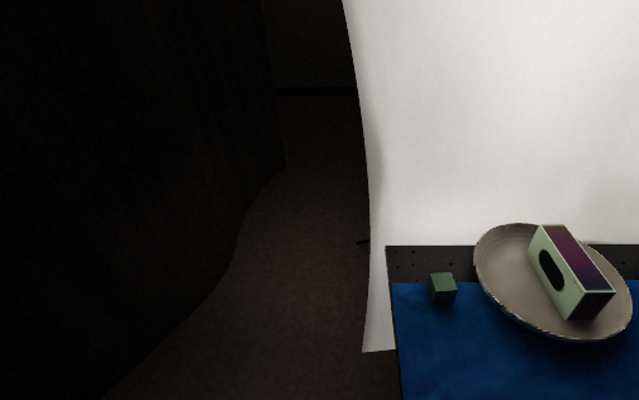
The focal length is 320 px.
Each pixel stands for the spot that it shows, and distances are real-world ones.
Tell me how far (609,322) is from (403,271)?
0.269m

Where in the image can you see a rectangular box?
[554, 266]

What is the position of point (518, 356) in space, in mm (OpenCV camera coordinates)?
(250, 193, 366)

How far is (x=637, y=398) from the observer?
31.7 centimetres

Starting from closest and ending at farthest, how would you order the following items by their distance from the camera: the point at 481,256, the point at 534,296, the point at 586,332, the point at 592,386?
the point at 592,386
the point at 586,332
the point at 534,296
the point at 481,256

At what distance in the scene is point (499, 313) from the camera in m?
0.410

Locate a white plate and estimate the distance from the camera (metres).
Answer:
[500, 281], 0.442 metres

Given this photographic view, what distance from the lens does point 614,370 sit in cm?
34.0

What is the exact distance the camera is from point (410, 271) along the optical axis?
479 mm

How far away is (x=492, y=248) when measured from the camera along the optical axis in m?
0.487

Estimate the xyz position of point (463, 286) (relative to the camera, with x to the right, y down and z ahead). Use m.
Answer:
(0.220, 0.130, 0.446)

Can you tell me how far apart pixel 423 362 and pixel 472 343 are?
0.070 metres

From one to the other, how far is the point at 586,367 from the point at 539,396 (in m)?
0.076

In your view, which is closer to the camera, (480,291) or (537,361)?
(537,361)

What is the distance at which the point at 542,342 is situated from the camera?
14.73 inches

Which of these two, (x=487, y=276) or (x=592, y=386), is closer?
(x=592, y=386)

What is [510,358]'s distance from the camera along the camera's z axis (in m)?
0.365

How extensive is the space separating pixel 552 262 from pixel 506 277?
64 mm

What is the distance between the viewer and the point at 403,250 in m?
0.513
